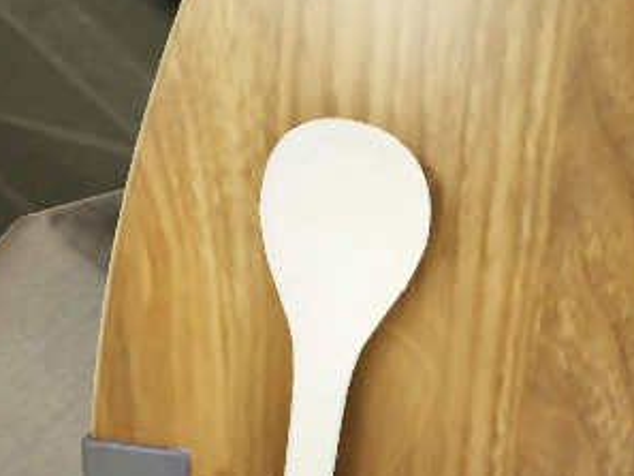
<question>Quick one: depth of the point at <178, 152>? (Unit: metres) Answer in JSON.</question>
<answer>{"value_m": 0.193}</answer>
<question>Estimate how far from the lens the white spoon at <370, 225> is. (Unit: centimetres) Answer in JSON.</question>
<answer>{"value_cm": 18.4}</answer>
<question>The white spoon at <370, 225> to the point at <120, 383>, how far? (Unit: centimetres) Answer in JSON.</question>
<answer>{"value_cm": 7.6}</answer>
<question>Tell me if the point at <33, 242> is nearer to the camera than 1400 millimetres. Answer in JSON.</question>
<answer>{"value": true}</answer>
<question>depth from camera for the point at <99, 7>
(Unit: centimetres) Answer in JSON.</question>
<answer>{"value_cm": 127.9}</answer>
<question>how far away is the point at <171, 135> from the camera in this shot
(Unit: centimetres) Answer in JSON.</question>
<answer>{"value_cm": 19.2}</answer>
